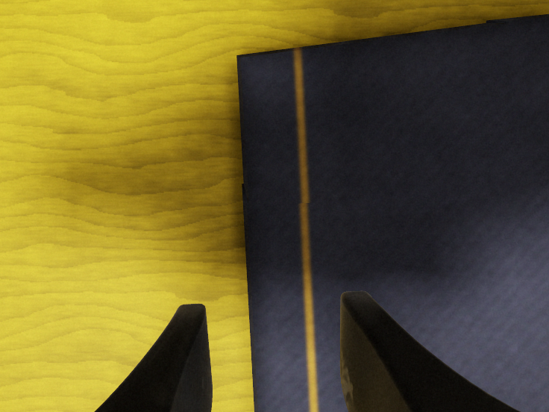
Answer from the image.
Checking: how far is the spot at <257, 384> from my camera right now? 147mm
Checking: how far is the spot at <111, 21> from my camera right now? 143mm
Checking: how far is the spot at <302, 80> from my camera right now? 140mm
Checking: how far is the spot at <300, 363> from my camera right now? 147mm
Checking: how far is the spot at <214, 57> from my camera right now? 143mm
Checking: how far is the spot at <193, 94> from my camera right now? 144mm
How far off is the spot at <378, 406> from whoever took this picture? 91mm
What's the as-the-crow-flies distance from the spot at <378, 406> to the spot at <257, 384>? 62mm
